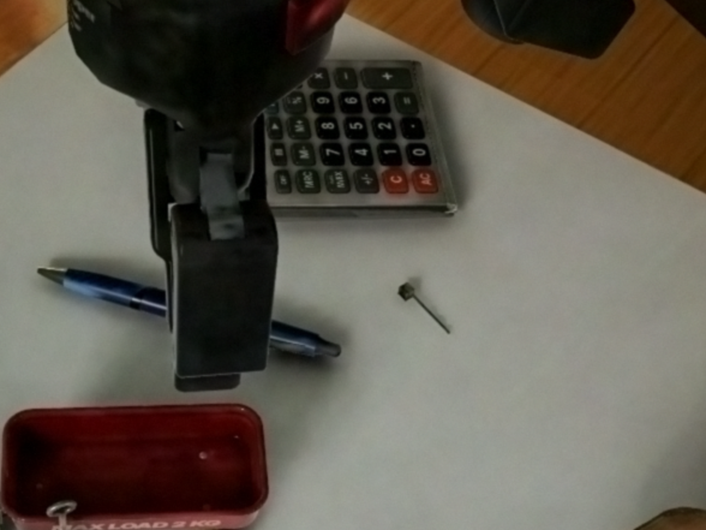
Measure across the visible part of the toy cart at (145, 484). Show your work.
True span ≈ 10.1 cm
Opposite edges: (0, 489), (267, 481)
Apparent span = √((267 - 0)² + (489 - 481)²) = 267 px
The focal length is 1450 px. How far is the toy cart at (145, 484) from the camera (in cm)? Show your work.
Depth = focal length · true span / apparent span = 1450 · 10.1 / 267 = 54.9 cm
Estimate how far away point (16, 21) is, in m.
1.844
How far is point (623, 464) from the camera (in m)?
0.614
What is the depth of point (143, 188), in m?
0.692
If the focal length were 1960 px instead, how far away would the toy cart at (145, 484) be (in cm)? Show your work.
Depth = focal length · true span / apparent span = 1960 · 10.1 / 267 = 74.1 cm
